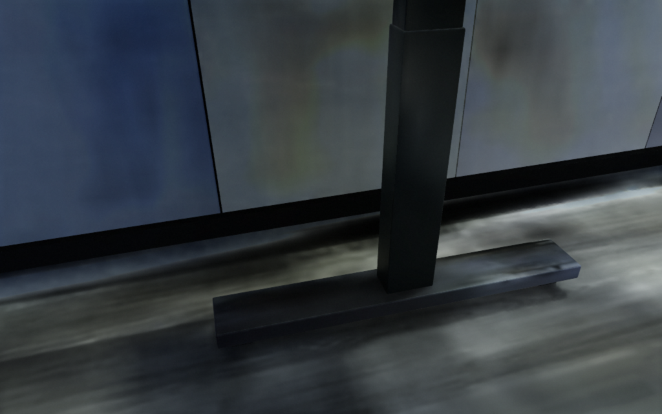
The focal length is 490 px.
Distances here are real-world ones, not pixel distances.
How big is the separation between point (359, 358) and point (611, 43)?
2.597 ft

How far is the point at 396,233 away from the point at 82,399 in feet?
1.671

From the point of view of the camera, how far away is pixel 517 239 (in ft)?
3.364

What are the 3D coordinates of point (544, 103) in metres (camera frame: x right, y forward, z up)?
(0.435, 1.002, 0.212)

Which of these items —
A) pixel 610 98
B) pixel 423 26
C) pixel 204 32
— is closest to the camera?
pixel 423 26

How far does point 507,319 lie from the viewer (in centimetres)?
82.2

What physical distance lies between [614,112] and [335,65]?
0.646 m

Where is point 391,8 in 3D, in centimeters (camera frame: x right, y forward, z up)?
(10.2, 82.4, 33.3)

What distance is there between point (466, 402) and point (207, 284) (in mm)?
496

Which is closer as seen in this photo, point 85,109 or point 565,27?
point 85,109

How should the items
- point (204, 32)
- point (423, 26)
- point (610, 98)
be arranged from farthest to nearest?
point (610, 98) → point (204, 32) → point (423, 26)

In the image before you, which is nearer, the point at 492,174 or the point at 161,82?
the point at 161,82

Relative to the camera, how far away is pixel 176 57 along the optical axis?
770 mm

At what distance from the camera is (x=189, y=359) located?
29.90 inches

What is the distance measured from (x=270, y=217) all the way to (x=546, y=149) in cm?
61.6

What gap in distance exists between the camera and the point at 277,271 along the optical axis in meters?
0.946

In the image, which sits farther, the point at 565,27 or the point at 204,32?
the point at 565,27

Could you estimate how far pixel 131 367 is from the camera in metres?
0.748

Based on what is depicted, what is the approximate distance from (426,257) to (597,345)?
0.302 meters

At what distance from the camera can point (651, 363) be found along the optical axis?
2.410 feet

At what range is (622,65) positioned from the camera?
100.9 cm

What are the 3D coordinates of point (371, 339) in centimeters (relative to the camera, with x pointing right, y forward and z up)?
(6.5, 78.7, -21.3)

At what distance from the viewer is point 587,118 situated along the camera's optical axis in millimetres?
1052
